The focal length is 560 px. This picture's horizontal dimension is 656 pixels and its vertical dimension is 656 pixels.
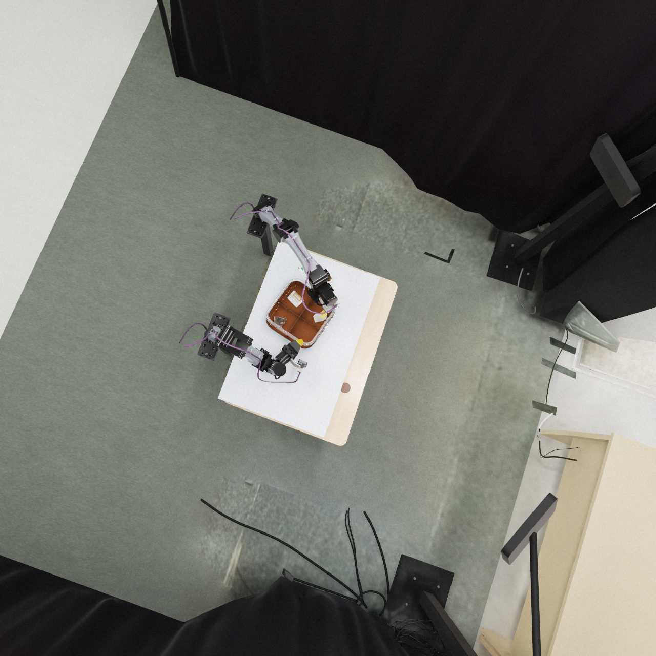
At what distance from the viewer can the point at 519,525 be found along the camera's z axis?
3.091 metres

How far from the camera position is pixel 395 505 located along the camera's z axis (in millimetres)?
3070

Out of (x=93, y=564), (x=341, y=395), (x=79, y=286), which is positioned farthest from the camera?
(x=79, y=286)

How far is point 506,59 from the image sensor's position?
83.29 inches

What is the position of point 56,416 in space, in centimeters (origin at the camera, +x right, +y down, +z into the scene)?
(-148.2, 48.3, 305.2)

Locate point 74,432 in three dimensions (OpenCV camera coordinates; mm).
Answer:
(-1380, 568, 3044)

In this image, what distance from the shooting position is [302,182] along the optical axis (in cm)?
333.9

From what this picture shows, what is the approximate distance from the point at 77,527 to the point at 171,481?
535 mm

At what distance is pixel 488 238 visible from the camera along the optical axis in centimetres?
334.4

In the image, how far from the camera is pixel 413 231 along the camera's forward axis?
3.326m

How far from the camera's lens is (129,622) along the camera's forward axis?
8.841 ft

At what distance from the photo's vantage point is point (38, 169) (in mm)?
3272

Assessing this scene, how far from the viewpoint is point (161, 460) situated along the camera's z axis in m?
3.044

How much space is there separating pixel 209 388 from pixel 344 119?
5.629 ft

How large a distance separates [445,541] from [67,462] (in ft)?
6.871

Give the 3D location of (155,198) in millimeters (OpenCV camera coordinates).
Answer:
(-1014, -758, 3276)

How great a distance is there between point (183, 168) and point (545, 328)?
2.331 metres

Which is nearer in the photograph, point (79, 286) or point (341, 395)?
point (341, 395)

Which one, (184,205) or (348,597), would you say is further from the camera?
(184,205)

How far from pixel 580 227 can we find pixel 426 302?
35.64 inches

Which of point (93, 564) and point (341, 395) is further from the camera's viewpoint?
point (93, 564)

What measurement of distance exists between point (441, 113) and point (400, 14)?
546 millimetres

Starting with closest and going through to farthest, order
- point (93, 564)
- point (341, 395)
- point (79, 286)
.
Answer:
point (341, 395) → point (93, 564) → point (79, 286)
